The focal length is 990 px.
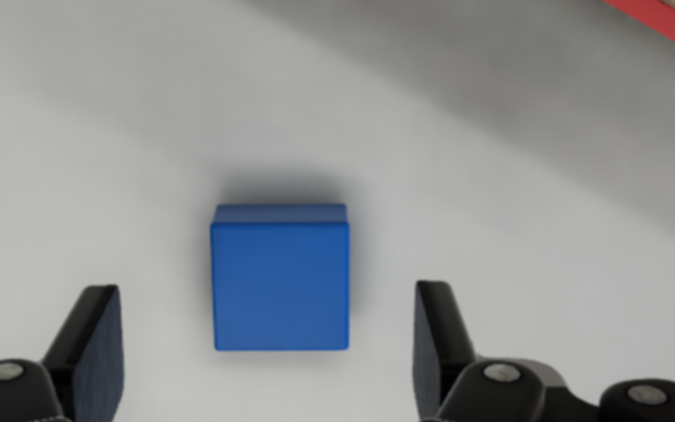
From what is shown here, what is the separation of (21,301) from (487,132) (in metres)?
0.112

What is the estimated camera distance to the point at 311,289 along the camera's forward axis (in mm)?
209

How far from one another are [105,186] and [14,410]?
0.315 ft

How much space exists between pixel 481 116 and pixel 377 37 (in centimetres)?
2.8

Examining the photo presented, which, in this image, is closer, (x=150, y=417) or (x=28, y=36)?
(x=28, y=36)

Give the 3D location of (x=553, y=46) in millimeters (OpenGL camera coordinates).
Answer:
(46, 35, -211)

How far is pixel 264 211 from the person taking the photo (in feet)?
0.700

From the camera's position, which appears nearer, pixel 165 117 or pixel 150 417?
pixel 165 117

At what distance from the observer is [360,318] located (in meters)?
0.229

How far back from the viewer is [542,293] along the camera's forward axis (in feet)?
0.747

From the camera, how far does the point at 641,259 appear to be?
8.90 inches

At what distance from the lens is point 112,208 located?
0.719 ft

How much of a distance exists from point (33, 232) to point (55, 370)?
0.266ft

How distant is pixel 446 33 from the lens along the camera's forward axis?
21.0 centimetres

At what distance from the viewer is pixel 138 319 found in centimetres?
22.7

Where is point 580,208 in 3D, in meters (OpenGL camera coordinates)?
(0.054, 0.001, -0.222)

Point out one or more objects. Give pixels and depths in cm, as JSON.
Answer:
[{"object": "blue block", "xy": [301, 252], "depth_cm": 20.7}]
